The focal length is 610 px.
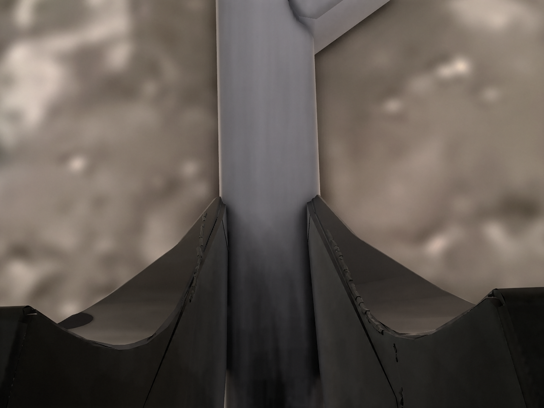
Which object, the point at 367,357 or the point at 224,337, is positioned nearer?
the point at 367,357

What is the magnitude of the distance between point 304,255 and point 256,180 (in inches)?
0.77

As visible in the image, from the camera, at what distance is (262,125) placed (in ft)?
0.445

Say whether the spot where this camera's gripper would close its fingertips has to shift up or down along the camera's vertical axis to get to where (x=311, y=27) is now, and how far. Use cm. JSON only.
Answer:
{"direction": "up", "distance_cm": 3.8}

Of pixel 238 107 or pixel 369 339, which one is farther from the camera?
pixel 238 107

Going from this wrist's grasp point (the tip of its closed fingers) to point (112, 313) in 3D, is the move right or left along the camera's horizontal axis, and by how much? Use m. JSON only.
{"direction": "left", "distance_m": 0.019}

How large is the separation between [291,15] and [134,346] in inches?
4.01

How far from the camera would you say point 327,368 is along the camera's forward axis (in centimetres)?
11.7

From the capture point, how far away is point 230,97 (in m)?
0.140

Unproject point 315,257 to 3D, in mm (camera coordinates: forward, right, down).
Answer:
(124, 9, 11)

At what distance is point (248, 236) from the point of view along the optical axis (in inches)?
5.25

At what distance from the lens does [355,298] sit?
8.1cm

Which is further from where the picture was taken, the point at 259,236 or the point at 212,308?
the point at 259,236

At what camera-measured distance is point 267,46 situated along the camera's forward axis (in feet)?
0.453

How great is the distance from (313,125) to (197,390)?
2.81 inches

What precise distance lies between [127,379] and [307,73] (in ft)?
0.330

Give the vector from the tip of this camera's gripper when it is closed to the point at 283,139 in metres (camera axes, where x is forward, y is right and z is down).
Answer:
(-0.008, 0.004, -0.011)

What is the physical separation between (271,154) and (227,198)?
0.56 inches

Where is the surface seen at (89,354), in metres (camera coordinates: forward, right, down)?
(0.045, -0.013, 0.011)

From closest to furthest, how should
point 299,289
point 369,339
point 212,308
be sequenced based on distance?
point 369,339, point 212,308, point 299,289

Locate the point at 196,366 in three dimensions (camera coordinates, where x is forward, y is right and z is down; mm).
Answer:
(94, -12, 25)

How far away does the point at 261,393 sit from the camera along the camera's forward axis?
128 millimetres

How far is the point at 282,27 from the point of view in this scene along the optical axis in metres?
0.140

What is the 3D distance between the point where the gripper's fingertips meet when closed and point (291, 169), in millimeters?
11

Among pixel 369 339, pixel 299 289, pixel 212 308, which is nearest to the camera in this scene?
pixel 369 339

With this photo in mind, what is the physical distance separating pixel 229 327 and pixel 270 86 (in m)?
0.054

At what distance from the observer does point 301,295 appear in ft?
0.433
